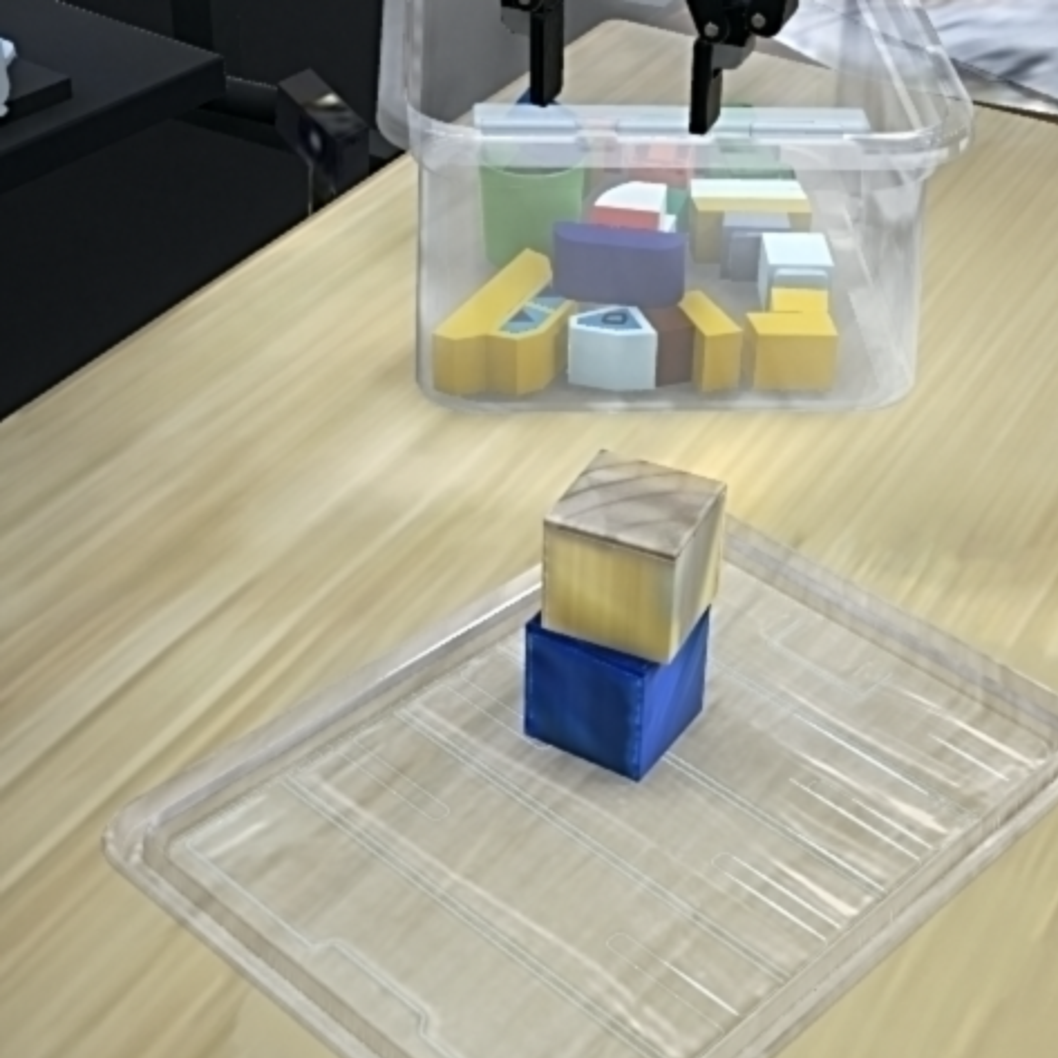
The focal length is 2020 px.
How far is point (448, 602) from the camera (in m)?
0.821
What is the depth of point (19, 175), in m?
1.122
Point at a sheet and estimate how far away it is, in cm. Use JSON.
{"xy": [980, 86], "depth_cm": 134.9}
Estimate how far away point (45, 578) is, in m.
0.817
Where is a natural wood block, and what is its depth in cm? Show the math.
Pixel: (645, 555)
Edges: (606, 646), (656, 463)
Size in pixels = sqrt((656 - 606)^2 + (646 - 463)^2) = 190 px
True size: about 6.8 cm
Depth = focal length * true size / size in pixels = 2020 * 6.8 / 190 = 72.3 cm
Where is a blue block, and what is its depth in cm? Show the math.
Pixel: (602, 692)
Edges: (523, 688), (704, 694)
Size in pixels = sqrt((704 - 523)^2 + (694 - 688)^2) = 181 px
True size: about 7.0 cm
Depth = focal length * true size / size in pixels = 2020 * 7.0 / 181 = 78.1 cm
